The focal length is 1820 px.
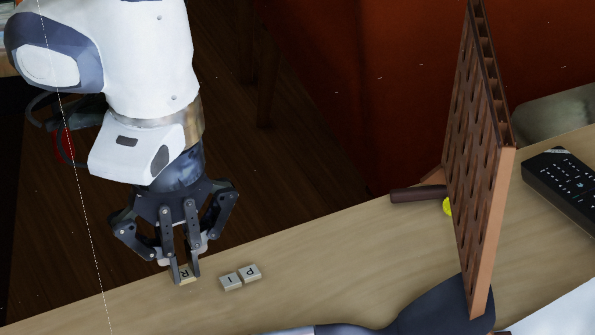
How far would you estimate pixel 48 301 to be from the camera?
3.037m

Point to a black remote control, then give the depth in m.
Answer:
[561, 186], 1.891 m

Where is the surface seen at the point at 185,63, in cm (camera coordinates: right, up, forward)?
(-10.3, 9.5, 166.5)

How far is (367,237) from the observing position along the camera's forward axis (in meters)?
1.903

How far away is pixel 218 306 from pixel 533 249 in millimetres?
327

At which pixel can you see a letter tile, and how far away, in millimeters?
(251, 272), 1865 millimeters

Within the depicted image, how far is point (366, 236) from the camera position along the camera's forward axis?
1904mm

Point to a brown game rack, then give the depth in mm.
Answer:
[476, 139], 1723 mm

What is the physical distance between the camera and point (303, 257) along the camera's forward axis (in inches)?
74.29

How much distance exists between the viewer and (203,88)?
11.498 feet

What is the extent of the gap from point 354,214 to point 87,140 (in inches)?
60.65

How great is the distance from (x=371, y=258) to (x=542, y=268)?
177 millimetres

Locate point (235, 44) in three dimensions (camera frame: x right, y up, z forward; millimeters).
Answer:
(-125, 245, 3620)

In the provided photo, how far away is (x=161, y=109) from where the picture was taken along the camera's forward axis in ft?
5.495

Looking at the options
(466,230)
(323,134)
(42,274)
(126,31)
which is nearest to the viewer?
(126,31)

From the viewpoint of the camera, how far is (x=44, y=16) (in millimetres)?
1728

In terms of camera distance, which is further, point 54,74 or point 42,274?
point 42,274

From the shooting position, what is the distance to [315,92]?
116.88 inches

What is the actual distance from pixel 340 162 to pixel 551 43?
0.718 meters
